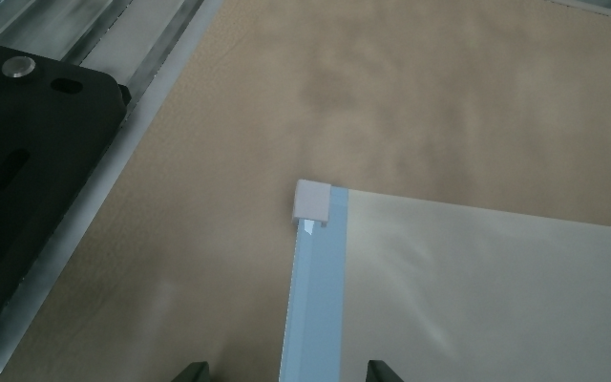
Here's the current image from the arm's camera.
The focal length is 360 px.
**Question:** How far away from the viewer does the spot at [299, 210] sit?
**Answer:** 11.3 centimeters

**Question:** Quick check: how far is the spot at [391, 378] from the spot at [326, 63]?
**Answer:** 12.7 centimeters

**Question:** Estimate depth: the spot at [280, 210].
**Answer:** 12.1 centimeters

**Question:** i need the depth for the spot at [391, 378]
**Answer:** 7.6 centimeters

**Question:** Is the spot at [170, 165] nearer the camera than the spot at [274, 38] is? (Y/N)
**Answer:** Y

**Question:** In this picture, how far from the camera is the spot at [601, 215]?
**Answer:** 13.4 centimeters

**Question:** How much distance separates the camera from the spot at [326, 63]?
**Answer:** 15.9 centimeters

